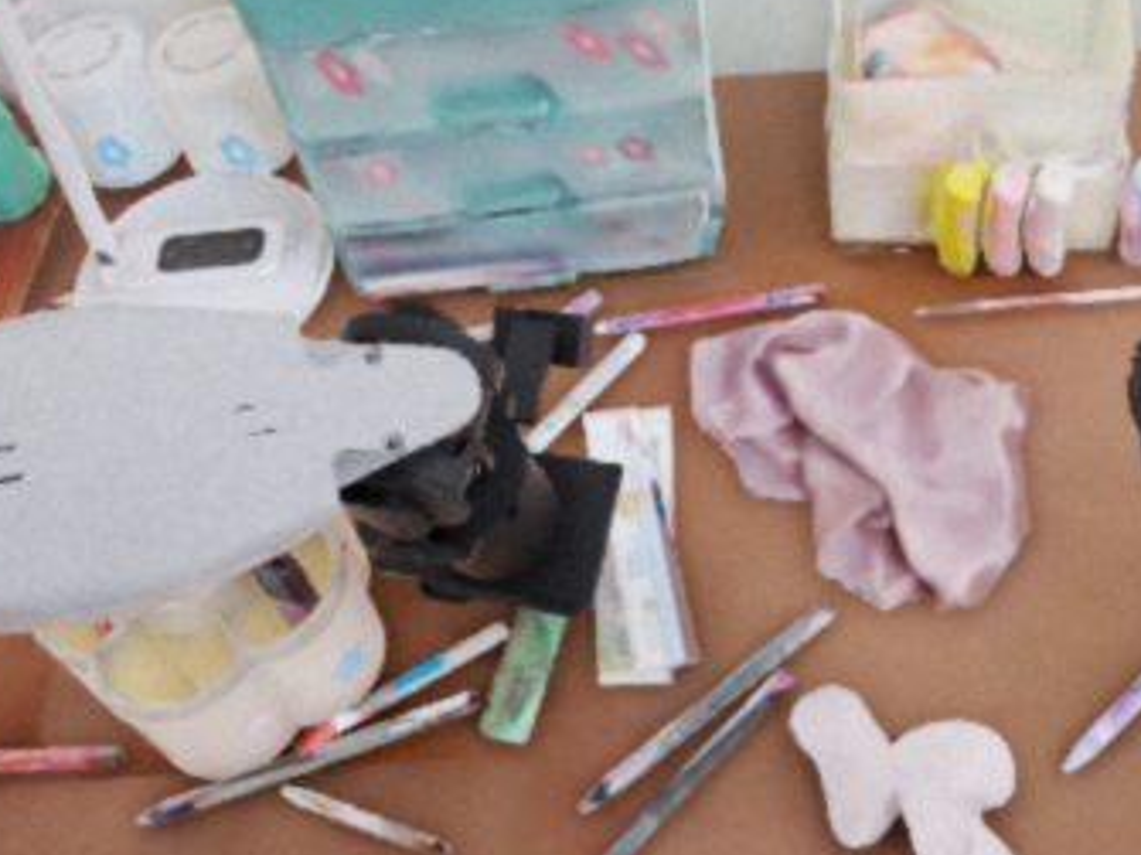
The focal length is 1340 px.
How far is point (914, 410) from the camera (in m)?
0.706
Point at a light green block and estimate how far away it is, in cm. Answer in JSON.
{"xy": [533, 648], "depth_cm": 66.6}
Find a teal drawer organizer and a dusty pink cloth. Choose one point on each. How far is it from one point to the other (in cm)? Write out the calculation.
Teal drawer organizer: pixel (498, 124), depth ≈ 72.0 cm
Dusty pink cloth: pixel (911, 485), depth ≈ 67.0 cm
Gap across the image ≈ 28.5 cm
Depth gap = 72.0 - 67.0 = 5.0 cm
Straight-line distance = sqrt(gap across the image^2 + depth gap^2) = sqrt(28.5^2 + 5.0^2) = 28.9 cm
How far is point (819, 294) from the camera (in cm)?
76.8
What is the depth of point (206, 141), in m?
0.892
